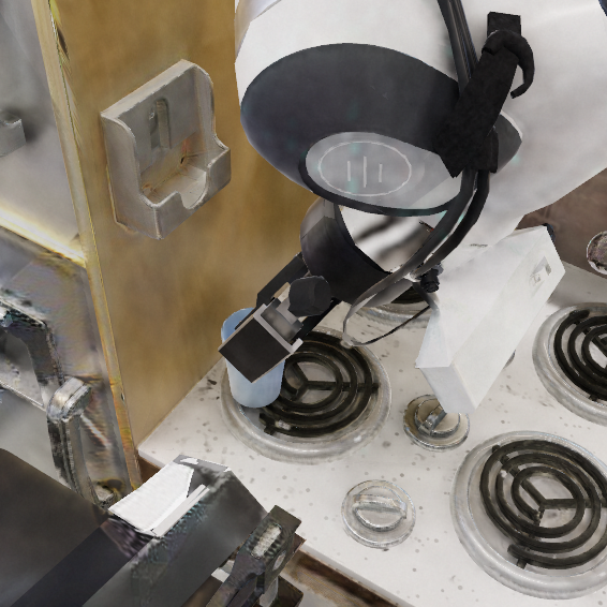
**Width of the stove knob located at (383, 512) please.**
Something like 36 millimeters.

